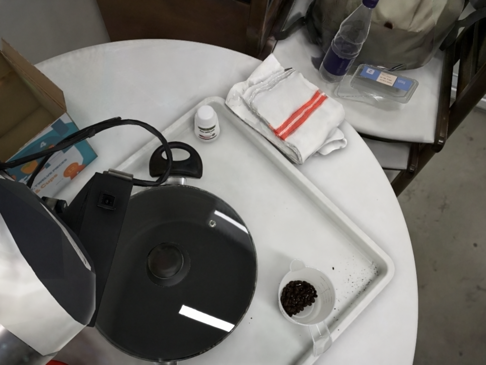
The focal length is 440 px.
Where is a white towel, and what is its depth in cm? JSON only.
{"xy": [278, 108], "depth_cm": 78.5}
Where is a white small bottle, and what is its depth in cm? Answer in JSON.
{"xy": [208, 128], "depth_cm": 76.8}
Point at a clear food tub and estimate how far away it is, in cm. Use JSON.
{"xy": [391, 84], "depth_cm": 99.5}
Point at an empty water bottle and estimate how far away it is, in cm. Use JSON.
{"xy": [348, 52], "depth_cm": 98.3}
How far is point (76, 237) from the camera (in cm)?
31.7
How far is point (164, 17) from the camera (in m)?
1.34
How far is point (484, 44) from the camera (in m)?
1.01
